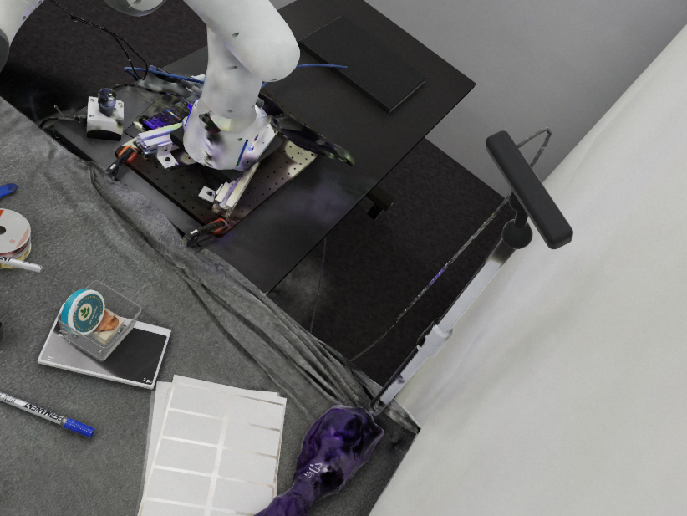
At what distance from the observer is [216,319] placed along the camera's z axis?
1.276 m

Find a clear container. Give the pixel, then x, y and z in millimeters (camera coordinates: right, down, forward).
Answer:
(127, 310), at (-382, 93, 1157)

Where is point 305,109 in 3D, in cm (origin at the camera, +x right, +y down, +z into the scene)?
(-10.3, -40.3, 172.9)

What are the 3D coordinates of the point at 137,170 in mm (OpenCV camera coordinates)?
(-445, -191, 1402)

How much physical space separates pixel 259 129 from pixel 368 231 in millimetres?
1178

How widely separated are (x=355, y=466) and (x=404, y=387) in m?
0.892

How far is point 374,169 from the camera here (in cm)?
169.0

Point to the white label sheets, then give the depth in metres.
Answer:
(207, 493), 1.092 metres

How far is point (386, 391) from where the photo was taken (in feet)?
3.977

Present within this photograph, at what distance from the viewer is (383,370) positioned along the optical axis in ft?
7.261

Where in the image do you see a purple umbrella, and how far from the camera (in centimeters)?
[315, 477], 111.8 centimeters

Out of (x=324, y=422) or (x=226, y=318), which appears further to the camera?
(x=226, y=318)

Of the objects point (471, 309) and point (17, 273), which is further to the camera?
point (471, 309)

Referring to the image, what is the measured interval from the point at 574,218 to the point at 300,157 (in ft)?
2.256

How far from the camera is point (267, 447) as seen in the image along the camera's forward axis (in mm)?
1170

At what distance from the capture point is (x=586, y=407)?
54.2 centimetres

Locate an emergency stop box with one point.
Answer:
[112,111]

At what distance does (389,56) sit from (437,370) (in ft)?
3.210

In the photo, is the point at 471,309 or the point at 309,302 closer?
the point at 471,309

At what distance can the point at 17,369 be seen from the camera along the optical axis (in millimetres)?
1103

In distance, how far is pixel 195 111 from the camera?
1.362 m
